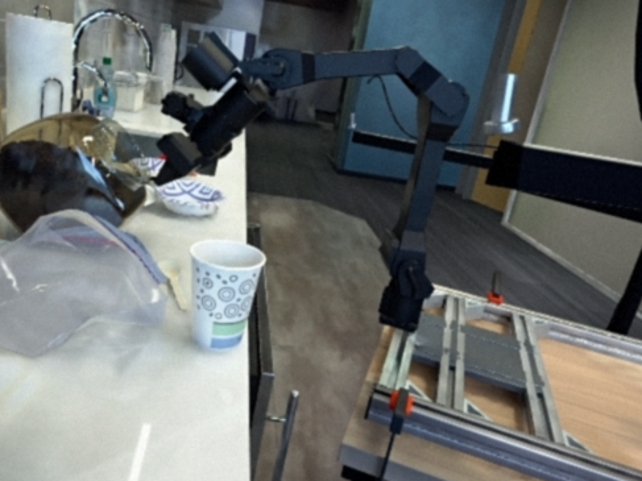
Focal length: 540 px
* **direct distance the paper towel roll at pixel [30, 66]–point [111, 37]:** 124.9 cm.
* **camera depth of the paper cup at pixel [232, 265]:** 65.8 cm.
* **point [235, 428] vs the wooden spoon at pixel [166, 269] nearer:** Point [235, 428].
